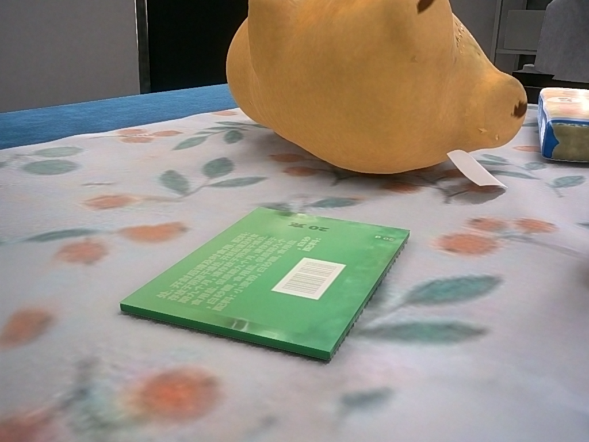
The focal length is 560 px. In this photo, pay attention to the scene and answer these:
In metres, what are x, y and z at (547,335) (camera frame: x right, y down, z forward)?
(0.073, 0.033, 0.163)

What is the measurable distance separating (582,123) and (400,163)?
120 mm

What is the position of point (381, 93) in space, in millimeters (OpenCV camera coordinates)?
(40, -59, 261)

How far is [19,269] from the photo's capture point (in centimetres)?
20.2

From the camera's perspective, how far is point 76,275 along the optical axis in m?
0.198

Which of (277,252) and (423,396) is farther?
(277,252)

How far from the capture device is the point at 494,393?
0.139 metres

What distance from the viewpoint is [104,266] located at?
204 mm

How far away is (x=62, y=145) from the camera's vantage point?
38.0 centimetres

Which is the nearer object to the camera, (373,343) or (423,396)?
(423,396)

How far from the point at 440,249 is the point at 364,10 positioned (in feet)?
0.371

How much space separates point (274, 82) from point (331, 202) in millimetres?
80

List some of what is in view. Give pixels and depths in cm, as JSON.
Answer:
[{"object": "green packet", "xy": [264, 272], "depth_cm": 19.2}, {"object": "yellow plush toy", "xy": [430, 74], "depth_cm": 25.9}]

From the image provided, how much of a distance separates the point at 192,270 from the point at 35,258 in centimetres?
6.4

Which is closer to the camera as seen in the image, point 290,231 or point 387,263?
point 387,263

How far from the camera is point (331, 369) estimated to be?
14.8 cm

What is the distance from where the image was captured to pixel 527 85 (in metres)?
0.676

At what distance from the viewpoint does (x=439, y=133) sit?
0.280m
